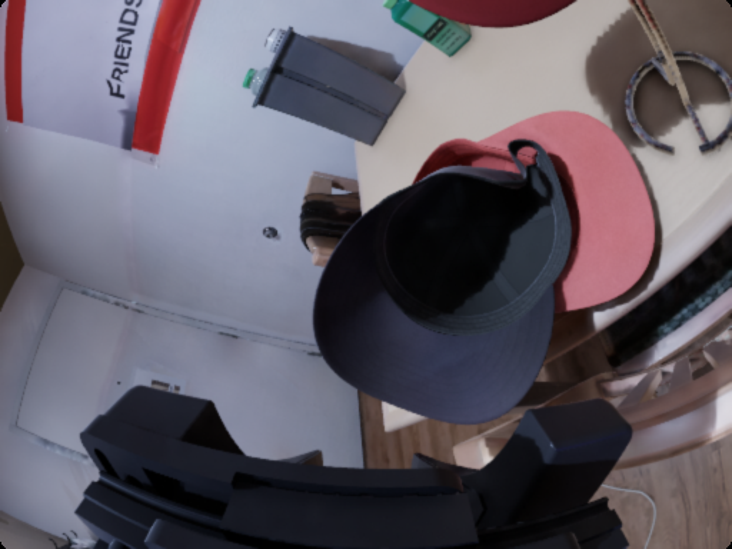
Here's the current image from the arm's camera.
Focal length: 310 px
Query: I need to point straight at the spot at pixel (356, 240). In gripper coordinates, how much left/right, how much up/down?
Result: Left 1.1 cm, up 8.6 cm.
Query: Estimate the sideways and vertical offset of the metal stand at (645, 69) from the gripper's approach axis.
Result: Right 29.2 cm, up 28.4 cm.
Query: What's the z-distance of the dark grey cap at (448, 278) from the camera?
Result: 30.2 cm.
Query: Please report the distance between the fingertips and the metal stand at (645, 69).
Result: 43.1 cm.
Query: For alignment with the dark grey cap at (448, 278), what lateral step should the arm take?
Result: Right 7.6 cm.
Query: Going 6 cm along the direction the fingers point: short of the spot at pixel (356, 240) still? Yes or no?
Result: Yes.
